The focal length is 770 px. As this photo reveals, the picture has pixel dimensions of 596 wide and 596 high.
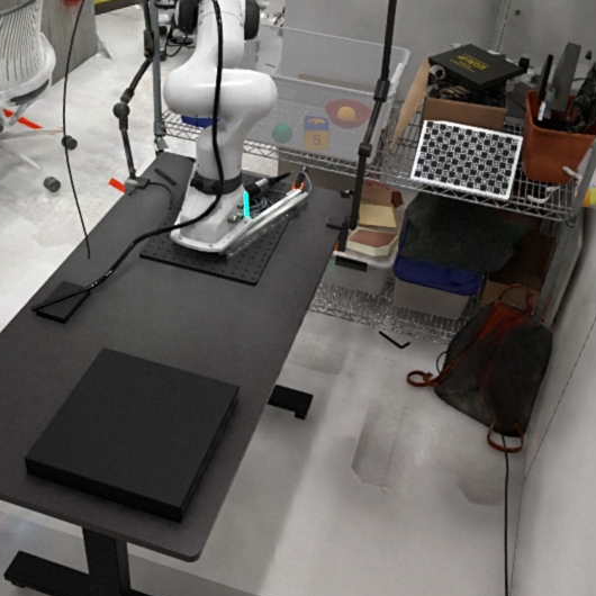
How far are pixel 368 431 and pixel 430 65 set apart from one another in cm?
121.6

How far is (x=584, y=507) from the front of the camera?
5.085ft

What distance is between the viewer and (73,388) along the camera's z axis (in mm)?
1481

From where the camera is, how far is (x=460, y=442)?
98.40 inches

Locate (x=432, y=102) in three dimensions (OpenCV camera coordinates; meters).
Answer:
(0.410, -0.596, 2.329)

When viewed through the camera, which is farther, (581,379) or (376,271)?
(376,271)

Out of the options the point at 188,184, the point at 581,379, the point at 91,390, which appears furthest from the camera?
the point at 188,184

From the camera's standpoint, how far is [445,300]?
2.69 metres

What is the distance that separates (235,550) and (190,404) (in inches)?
32.57

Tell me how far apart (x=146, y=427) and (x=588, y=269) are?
1426 mm

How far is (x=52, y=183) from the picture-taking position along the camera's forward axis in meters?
3.36

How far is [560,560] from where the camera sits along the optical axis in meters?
1.63

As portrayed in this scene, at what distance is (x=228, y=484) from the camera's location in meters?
1.41

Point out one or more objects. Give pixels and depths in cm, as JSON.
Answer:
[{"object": "tall grey box", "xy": [569, 65], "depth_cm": 232.6}, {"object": "rucksack", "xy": [489, 344], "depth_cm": 247.6}, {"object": "brown cardboard box", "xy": [468, 111], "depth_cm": 232.3}, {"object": "black square box", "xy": [138, 407], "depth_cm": 145.9}]

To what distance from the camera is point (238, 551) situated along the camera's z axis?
2137 millimetres

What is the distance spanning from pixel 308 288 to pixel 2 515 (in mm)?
1110

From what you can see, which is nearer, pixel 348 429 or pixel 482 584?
pixel 482 584

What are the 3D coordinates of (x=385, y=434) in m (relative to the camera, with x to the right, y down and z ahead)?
(0.282, 0.443, 2.498)
